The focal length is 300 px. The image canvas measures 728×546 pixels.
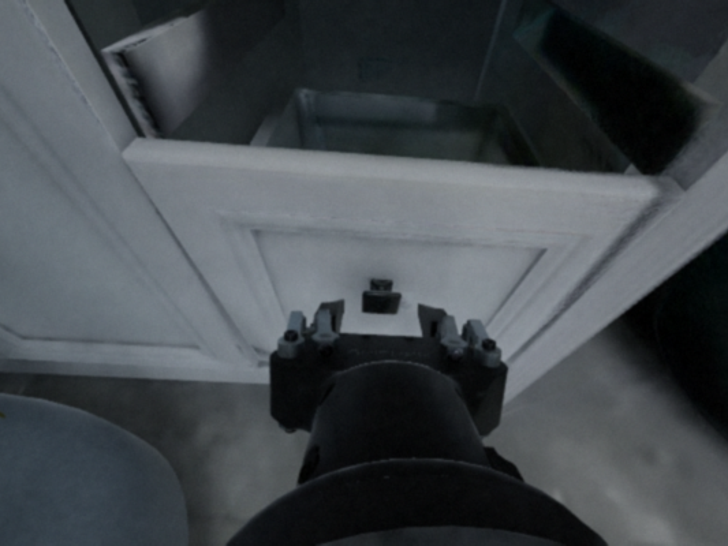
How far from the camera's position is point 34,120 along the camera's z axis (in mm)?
154

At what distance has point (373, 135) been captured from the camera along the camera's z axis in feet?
1.310

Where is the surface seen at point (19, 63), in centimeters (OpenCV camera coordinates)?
(-14.3, -8.8, 13.5)

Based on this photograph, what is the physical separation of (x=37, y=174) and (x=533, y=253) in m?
0.313

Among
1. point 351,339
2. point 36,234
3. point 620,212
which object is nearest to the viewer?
point 351,339

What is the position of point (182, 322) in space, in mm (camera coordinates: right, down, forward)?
(-176, 49, 306)

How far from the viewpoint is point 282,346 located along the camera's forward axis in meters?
0.115

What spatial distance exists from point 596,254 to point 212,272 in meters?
0.272

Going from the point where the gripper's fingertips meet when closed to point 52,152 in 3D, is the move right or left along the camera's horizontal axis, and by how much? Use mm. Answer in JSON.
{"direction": "left", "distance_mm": 177}

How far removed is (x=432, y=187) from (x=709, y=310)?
2.173 ft

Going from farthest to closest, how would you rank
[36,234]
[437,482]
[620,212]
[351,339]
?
[36,234]
[620,212]
[351,339]
[437,482]

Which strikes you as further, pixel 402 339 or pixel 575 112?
pixel 575 112

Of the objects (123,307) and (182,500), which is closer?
(123,307)

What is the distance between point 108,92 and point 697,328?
0.845m

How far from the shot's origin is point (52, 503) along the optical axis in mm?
275

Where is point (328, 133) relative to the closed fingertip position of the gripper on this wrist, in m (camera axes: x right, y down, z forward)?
(-0.059, -0.208, 0.167)

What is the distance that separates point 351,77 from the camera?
0.544 meters

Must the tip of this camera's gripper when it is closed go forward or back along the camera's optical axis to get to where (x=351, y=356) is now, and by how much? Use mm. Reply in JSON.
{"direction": "back", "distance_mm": 115}

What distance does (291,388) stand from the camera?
0.353ft

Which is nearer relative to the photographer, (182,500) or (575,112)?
(575,112)

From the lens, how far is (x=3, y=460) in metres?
0.288

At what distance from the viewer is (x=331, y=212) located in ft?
0.588

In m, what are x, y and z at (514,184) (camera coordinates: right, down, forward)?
(0.080, -0.047, 0.156)

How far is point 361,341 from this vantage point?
13.4 cm

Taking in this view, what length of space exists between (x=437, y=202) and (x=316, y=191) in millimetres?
68

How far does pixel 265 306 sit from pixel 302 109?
25.6cm

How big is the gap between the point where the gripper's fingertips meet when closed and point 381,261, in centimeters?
3.4
